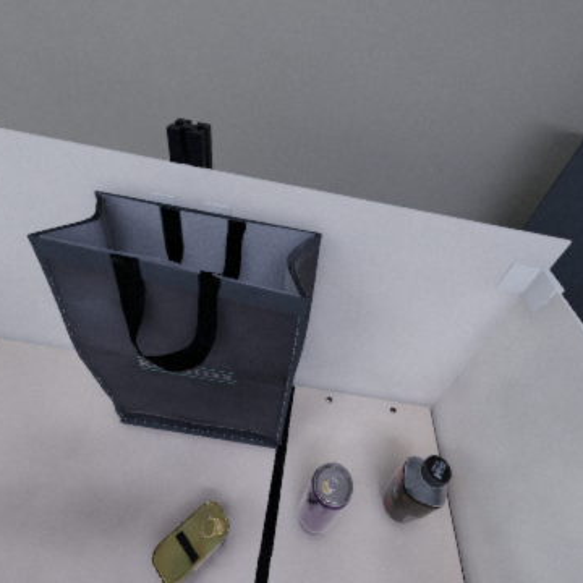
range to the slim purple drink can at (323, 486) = 0.438 metres
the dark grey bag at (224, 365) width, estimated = 0.298 metres
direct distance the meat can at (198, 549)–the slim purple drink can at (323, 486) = 0.194 metres
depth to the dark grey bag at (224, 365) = 0.449 metres
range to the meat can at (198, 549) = 0.450 metres
